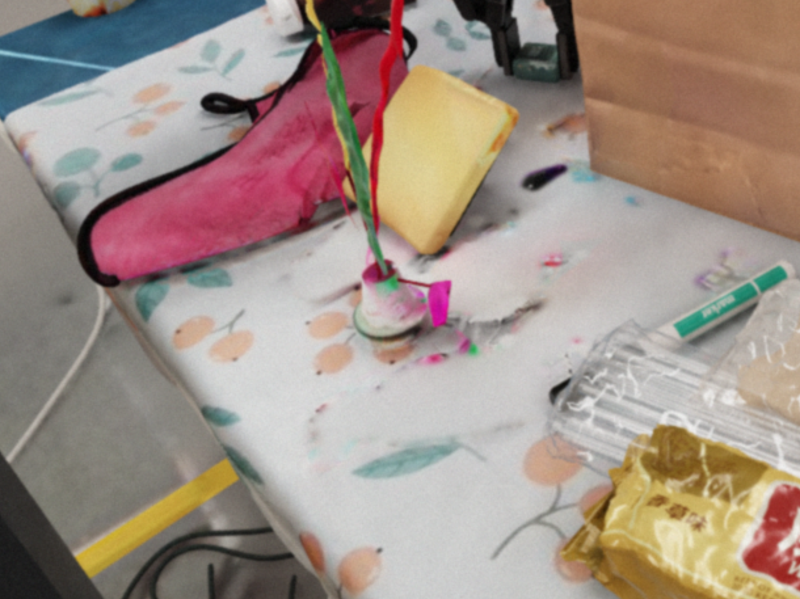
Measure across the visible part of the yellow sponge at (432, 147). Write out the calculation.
Real size ~ 9.4 cm
Opposite edges: (388, 225), (469, 84)
Apparent size = sqrt((469 - 388)**2 + (225 - 84)**2) = 163 px
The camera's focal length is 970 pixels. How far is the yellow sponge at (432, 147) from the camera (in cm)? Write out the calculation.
Distance from the camera = focal length * real size / apparent size = 970 * 9.4 / 163 = 55.9 cm
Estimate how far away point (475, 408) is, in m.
0.457
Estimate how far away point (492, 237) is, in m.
0.556
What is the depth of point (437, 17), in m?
0.789
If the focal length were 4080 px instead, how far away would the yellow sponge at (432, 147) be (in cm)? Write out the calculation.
Distance from the camera = focal length * real size / apparent size = 4080 * 9.4 / 163 = 235.3 cm
